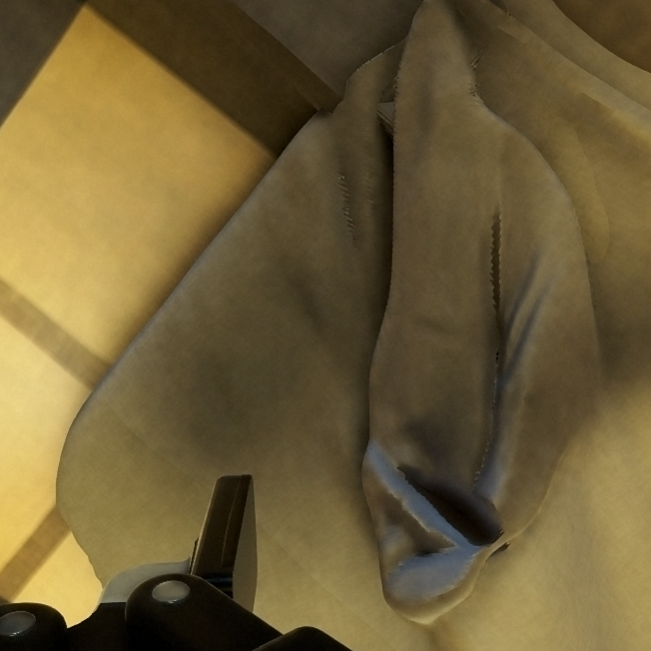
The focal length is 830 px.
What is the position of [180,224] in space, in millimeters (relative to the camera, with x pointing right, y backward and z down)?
(-40, -230, -28)

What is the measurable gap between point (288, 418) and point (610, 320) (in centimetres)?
8.7

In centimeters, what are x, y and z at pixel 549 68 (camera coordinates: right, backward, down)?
(5.1, -18.9, -5.8)

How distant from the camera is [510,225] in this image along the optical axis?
184 mm

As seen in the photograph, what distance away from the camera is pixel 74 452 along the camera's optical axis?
232 mm

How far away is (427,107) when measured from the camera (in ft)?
0.584

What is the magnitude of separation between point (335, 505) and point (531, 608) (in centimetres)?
5.3

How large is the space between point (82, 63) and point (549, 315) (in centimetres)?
14.0

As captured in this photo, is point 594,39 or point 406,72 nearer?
point 406,72

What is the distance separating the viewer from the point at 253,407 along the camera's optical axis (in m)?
0.216

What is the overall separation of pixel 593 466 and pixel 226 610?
5.31 inches

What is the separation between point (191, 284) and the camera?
21.6 centimetres

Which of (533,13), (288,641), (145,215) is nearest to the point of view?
(288,641)

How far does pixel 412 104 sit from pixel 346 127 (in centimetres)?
2.7

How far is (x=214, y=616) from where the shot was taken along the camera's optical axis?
0.337 ft

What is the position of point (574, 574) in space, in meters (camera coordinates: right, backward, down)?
(0.060, -0.202, 0.060)

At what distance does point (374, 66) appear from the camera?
7.93 inches

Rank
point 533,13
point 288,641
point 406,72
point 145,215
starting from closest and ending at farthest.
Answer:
point 288,641 → point 406,72 → point 533,13 → point 145,215

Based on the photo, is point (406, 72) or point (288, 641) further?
point (406, 72)

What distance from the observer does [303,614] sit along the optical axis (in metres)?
0.224

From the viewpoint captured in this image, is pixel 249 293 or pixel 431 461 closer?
pixel 431 461

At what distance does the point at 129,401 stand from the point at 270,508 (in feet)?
0.153

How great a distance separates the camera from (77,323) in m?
0.233
